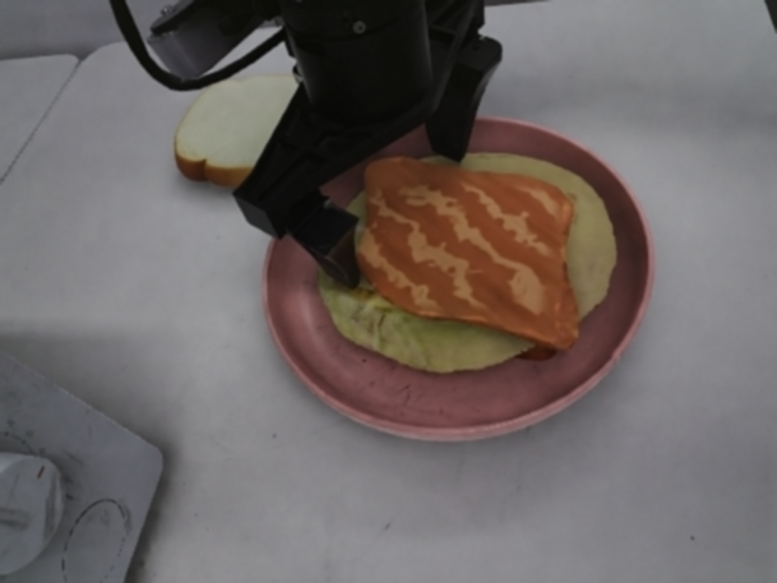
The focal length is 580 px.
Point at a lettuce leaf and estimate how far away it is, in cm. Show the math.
Pixel: (360, 324)
Edges: (318, 291), (494, 365)
Apparent size = √((494 - 318)² + (365 - 291)²) = 191 px
Actual size ≈ 10.5 cm
Distance = focal length · actual size / apparent size = 580 · 10.5 / 191 = 31.9 cm
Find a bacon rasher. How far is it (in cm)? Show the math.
Pixel: (425, 245)
Edges: (362, 235), (567, 266)
Apparent size = √((567 - 362)² + (266 - 235)²) = 207 px
Actual size ≈ 11.5 cm
Distance = focal length · actual size / apparent size = 580 · 11.5 / 207 = 32.2 cm
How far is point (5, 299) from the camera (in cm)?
40.7
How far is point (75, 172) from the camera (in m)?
0.472
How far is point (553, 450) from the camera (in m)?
0.280
